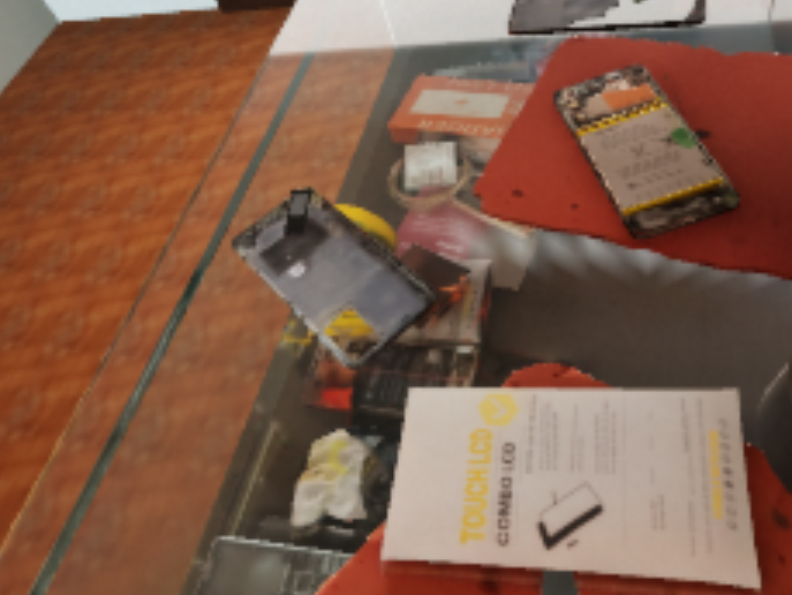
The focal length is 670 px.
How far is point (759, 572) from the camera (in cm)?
30.3
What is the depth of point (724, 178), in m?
0.433
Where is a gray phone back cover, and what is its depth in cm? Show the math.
Position in the image: (344, 250)
Edge pixels: (294, 312), (371, 235)
Size in the image = sqrt((371 - 294)^2 + (312 - 235)^2) = 109 px
Physical size ≈ 7.7 cm
Depth = focal length * physical size / size in the image = 670 * 7.7 / 109 = 47.3 cm
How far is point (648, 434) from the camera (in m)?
0.334
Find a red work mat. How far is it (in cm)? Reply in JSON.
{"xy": [783, 209], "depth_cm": 41.5}
